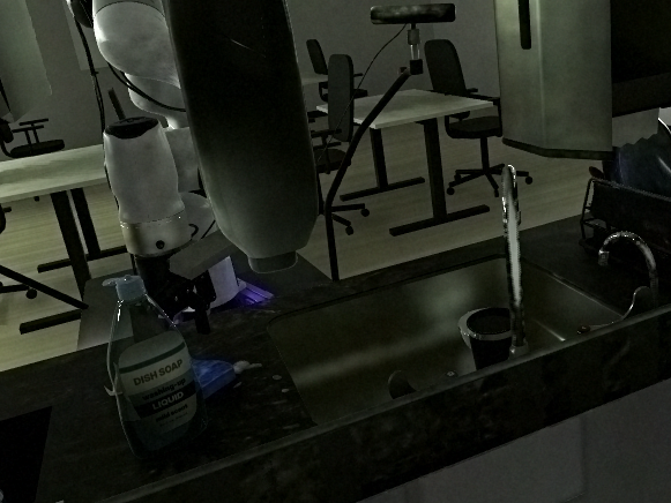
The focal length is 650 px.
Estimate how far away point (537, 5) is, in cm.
74.1
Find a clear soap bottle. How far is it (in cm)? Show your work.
Position in the image: (165, 405)
Edge pixels: (128, 274), (172, 449)
Span in pixels = √((172 − 128)² + (449 − 274)²) = 180 px
Physical span ≈ 23.8 cm
Depth = focal length × physical span ÷ span in pixels = 650 × 23.8 ÷ 180 = 85.9 cm
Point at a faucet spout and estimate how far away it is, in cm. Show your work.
Position in the image: (507, 211)
Edge pixels: (509, 165), (517, 346)
Span in pixels = √((517 − 509)² + (346 − 165)²) = 181 px
Physical span ≈ 23.6 cm
Depth = focal length × physical span ÷ span in pixels = 650 × 23.6 ÷ 181 = 84.8 cm
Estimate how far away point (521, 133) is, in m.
0.836
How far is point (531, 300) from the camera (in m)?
1.336
